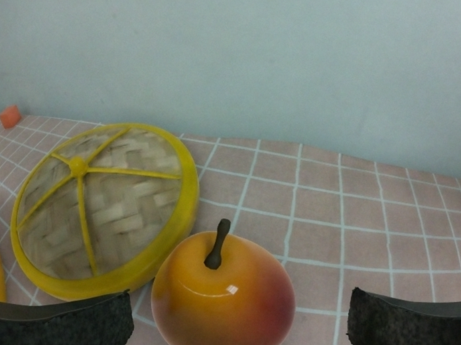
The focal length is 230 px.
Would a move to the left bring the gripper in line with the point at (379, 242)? no
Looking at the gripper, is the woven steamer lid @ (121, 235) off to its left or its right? left
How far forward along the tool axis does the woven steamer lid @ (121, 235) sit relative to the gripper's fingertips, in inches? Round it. 3 inches
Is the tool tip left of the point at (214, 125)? no
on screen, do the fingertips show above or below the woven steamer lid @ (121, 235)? below
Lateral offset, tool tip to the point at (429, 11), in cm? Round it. 17 centimeters right
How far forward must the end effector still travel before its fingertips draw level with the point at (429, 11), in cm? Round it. 2 centimeters
